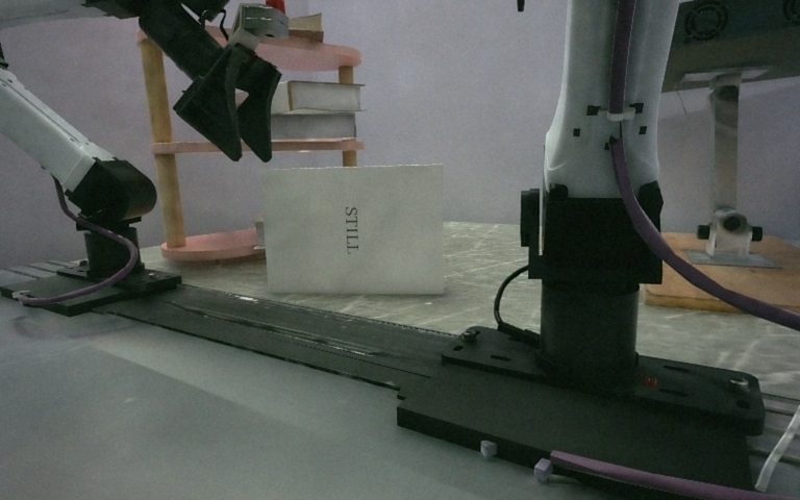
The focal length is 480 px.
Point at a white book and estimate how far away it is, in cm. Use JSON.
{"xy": [318, 243], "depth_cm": 59.0}
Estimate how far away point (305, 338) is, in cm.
45.1
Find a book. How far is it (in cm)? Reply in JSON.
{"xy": [301, 30], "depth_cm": 75.0}
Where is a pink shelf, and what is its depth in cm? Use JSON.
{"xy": [157, 117], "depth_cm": 73.8}
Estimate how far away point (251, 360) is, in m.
0.401
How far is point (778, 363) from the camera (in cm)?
37.7
